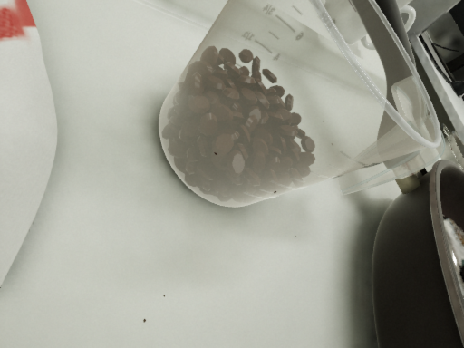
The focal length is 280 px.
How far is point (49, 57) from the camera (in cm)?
10.7
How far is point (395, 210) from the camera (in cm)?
19.7
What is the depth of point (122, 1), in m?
0.144
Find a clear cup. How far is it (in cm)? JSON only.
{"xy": [288, 59], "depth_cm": 6.6}
